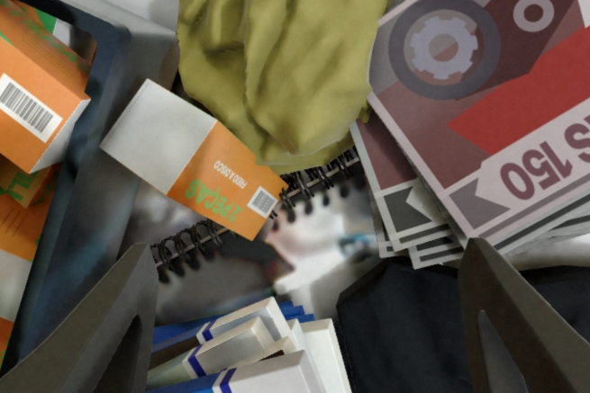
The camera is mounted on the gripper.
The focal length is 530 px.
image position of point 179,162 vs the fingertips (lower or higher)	higher
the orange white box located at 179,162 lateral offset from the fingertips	0.058 metres left
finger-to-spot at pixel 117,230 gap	0.283 metres
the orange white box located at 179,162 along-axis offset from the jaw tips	0.110 metres
